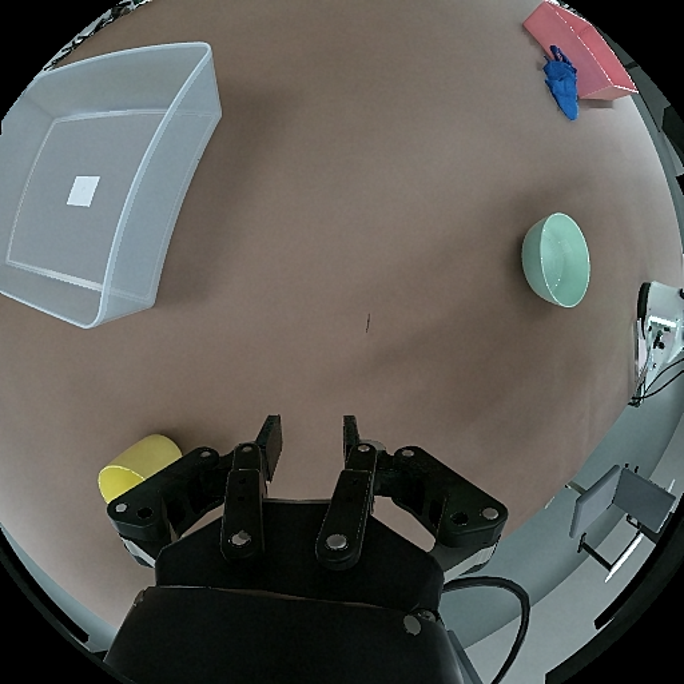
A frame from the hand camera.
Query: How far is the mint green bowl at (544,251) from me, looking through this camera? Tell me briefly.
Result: The mint green bowl at (544,251) sits about 11.6 in away.
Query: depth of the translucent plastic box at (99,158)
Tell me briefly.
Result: Roughly 7.3 in.
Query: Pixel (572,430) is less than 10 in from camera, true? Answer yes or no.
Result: no
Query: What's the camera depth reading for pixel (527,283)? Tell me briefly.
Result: Roughly 12.0 in.
